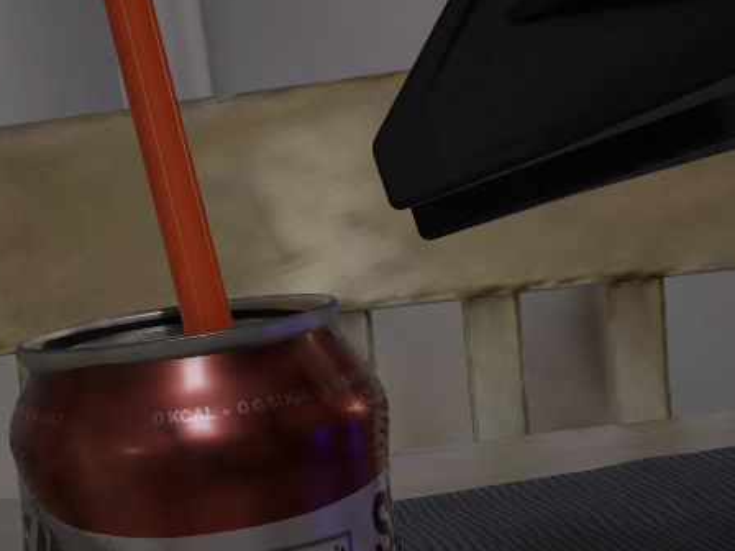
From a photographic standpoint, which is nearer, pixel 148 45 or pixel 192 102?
pixel 148 45

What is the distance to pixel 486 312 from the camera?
1.358m

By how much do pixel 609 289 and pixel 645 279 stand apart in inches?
0.61

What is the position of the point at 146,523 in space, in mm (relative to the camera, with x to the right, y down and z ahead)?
(-35, 39, 522)

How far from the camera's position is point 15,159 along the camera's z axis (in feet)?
4.562

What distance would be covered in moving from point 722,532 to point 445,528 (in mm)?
106

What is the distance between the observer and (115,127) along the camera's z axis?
1.390 m

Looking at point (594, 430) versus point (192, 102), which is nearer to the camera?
point (594, 430)

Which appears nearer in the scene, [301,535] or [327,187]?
[301,535]

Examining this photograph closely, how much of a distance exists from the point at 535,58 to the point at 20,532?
0.650 m

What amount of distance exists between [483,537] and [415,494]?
12.0 centimetres

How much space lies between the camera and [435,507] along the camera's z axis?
107.4 cm

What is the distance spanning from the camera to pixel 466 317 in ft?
4.461

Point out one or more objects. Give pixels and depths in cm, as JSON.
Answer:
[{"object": "orange straw", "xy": [140, 18], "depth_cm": 57.0}]

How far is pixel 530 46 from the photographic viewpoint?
548 millimetres

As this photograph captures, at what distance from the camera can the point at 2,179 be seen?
1389mm

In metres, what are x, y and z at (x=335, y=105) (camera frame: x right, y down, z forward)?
(-0.013, -0.071, 1.378)

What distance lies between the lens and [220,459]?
522mm
